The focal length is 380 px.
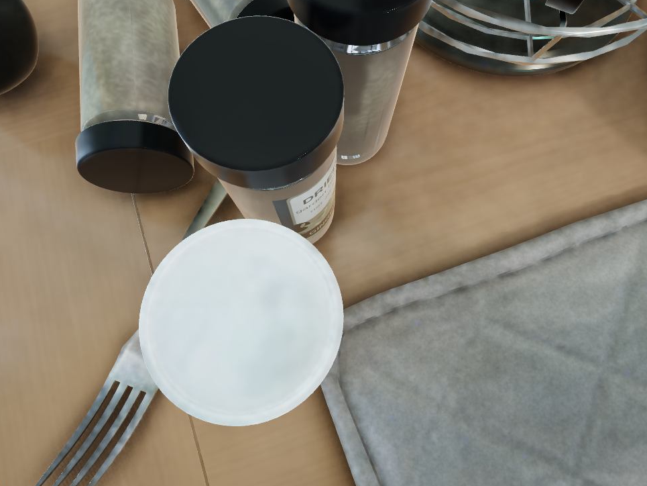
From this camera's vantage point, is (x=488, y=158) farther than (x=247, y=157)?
Yes

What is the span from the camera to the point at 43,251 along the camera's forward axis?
177mm

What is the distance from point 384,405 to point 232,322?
0.316 feet

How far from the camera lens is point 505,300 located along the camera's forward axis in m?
0.160

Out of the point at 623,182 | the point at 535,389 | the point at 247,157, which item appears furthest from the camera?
the point at 623,182

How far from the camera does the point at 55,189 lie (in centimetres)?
18.4

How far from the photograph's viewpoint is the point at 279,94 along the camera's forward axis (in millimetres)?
92

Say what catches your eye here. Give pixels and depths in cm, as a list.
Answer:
- fork (132, 358): 16.1 cm

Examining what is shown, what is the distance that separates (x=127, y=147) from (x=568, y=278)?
0.184 m

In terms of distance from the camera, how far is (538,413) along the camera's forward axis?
148 mm

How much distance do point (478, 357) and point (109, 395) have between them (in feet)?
0.506

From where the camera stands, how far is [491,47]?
0.611ft

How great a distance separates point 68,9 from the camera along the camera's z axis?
0.209m

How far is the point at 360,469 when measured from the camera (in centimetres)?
14.6

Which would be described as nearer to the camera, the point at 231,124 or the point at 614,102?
the point at 231,124

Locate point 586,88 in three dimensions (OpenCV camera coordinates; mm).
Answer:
(136, -80, 195)

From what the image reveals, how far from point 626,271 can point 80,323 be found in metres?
0.238

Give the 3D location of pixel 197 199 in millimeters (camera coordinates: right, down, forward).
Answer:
(-60, -21, 182)
